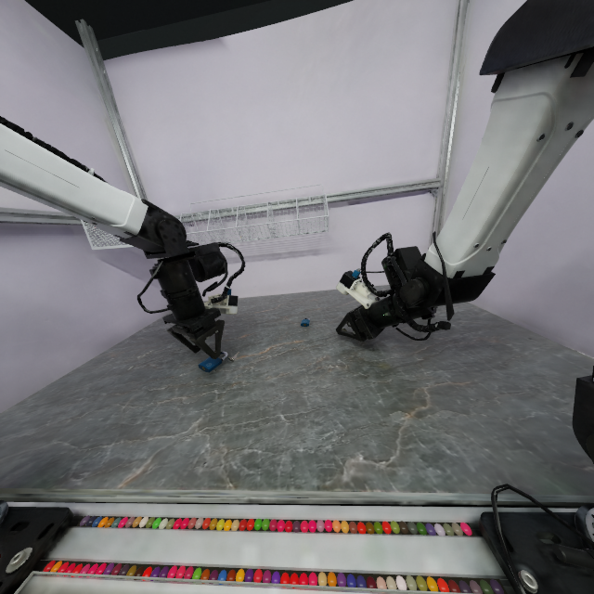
**Question:** Could you estimate how far point (14, 460) is from the camera? Round it. Spell it out.
**Answer:** Twenty-eight centimetres

**Question:** Point (67, 161) or point (538, 527): which one is farther away from the camera?
**Answer:** Point (67, 161)

**Question:** the depth at point (164, 226)? Round it. Spell it out.
**Answer:** Thirty centimetres

**Question:** Which one is closer up, point (542, 473) or point (259, 213)?
**Answer:** Point (542, 473)

